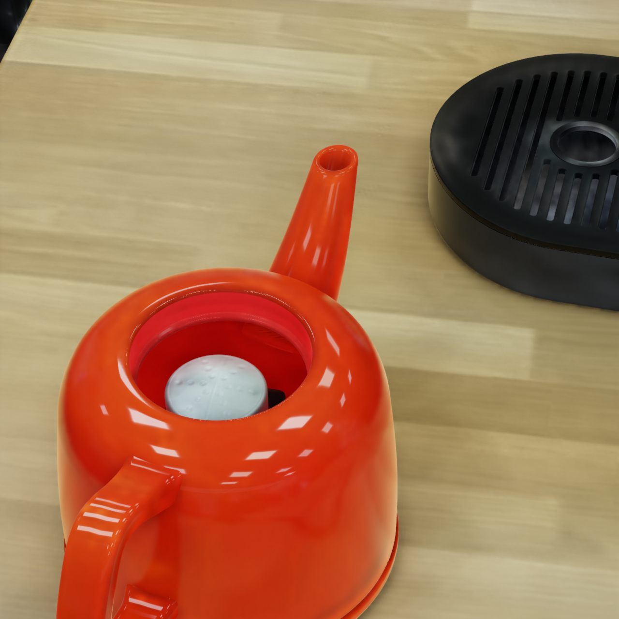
Depth to the point at (x=508, y=492), please. In mm, please. Tell me briefly.
The point at (x=508, y=492) has a depth from the camera of 605 mm.
The point at (x=368, y=341) is how far from the camera? In mm, please. Tell me briefly.
Along the camera's viewing axis, the point at (x=368, y=341) is 550 mm out.
Give me the range from the camera to the point at (x=608, y=445). In mm, please. Tell me briefly.
The point at (x=608, y=445) sits 620 mm from the camera.
How far from the camera would you say the point at (x=464, y=154) is? In mm, please. Tell me briefly.
The estimated depth of the point at (x=464, y=154) from the camera is 691 mm.
The point at (x=608, y=503) is how far from the camera? In mm, please. Tell me briefly.
The depth of the point at (x=608, y=503) is 601 mm.
distance the point at (x=514, y=225) and the point at (x=608, y=503)
In mm, please. Tell me briefly.
distance from the point at (x=514, y=225) to the point at (x=608, y=503) is roughly 114 mm
what is distance of the point at (x=38, y=479) to the camera
In mm, please. Tell me briefly.
In this image, the depth of the point at (x=38, y=479) is roughly 614 mm.
Based on this photo, what's the distance between the point at (x=38, y=479) and the point at (x=368, y=341)? In mm, please. Tell me briefly.
The distance of the point at (x=38, y=479) from the point at (x=368, y=341) is about 135 mm.
